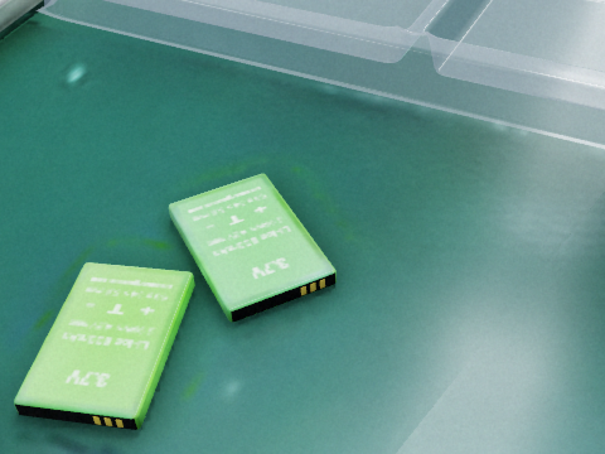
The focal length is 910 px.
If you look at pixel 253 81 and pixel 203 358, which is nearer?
pixel 203 358

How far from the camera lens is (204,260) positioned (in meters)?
0.267

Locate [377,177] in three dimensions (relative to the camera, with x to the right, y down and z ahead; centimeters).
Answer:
(2.5, -1.7, 30.1)

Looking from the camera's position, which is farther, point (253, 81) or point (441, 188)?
point (253, 81)

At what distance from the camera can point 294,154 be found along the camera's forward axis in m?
0.313

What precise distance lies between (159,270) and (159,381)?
3.7cm

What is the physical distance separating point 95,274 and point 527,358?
124mm

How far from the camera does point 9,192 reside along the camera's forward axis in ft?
1.004

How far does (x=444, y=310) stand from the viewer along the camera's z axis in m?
0.255

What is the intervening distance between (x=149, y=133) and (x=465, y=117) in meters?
0.114

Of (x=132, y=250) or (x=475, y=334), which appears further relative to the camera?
(x=132, y=250)

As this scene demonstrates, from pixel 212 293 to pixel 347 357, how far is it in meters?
0.046

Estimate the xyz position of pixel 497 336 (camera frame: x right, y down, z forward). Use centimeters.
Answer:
(5.3, 3.0, 24.7)

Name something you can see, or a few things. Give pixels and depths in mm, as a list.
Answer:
- green battery (100, 371): 237 mm

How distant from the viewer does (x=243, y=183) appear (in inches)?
11.56

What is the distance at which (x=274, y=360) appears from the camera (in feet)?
0.803

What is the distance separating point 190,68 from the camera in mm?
359

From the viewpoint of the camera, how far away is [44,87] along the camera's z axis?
355 mm
